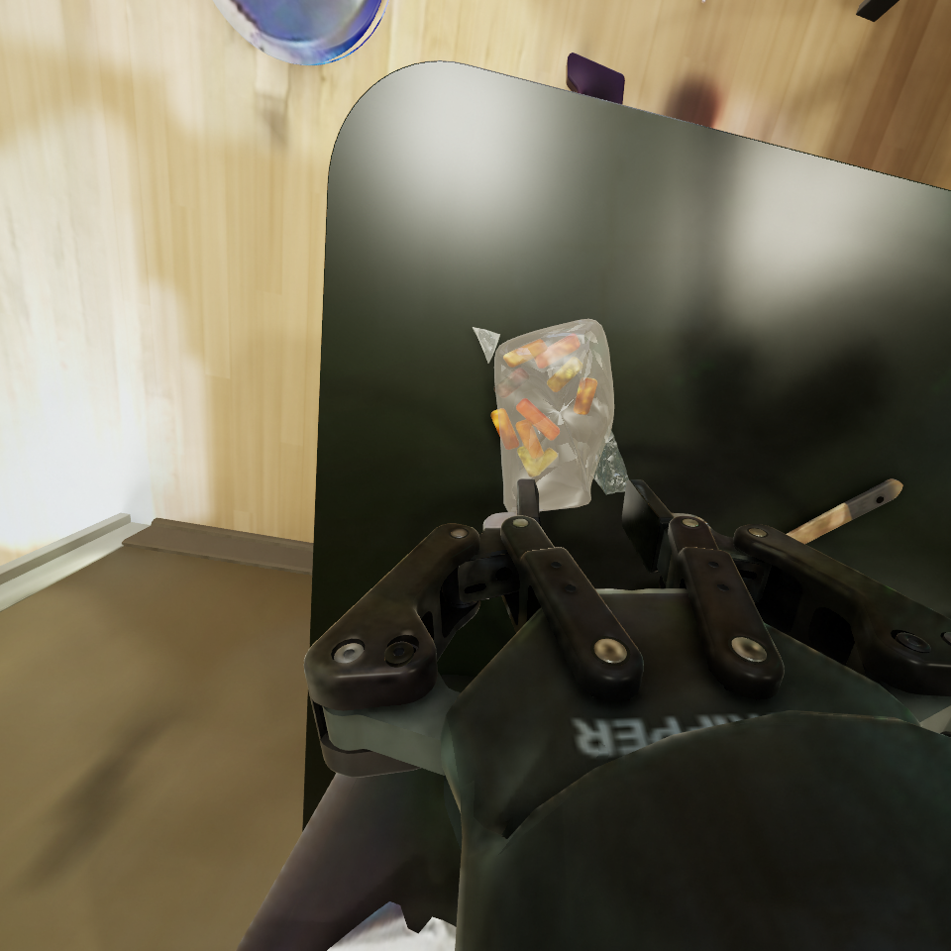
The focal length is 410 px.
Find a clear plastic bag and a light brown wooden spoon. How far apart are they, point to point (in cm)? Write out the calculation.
Clear plastic bag: at (574, 375), depth: about 27.3 cm
Light brown wooden spoon: at (866, 499), depth: about 33.2 cm
Offset across the image: about 25.8 cm
Depth offset = 33.2 - 27.3 = 5.9 cm
Straight-line distance = sqrt(offset across the image^2 + depth offset^2) = sqrt(25.8^2 + 5.9^2) = 26.5 cm
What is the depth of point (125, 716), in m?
0.627
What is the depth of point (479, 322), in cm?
29.0
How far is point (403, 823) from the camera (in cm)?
25.2
